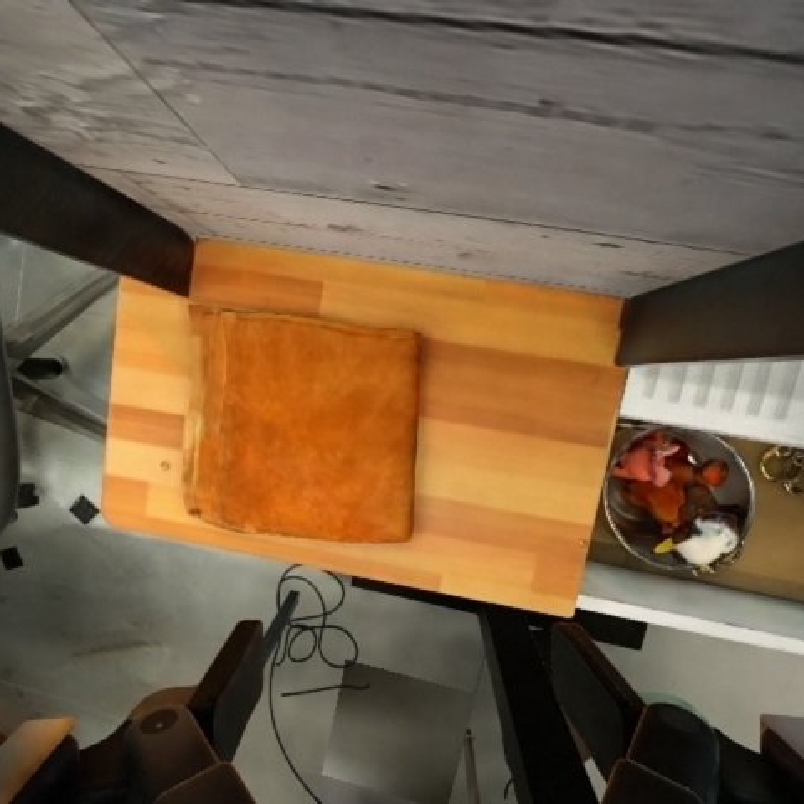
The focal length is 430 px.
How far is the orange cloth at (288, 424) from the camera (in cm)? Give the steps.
True span ≈ 18.5 cm
Edges: (187, 420), (418, 431)
Span in pixels = √((418 − 187)² + (431 − 420)²) = 231 px
Depth = focal length × true span / span in pixels = 430 × 18.5 / 231 = 34.4 cm
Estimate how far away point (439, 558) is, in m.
0.342
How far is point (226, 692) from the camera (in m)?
0.098
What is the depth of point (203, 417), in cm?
34.4
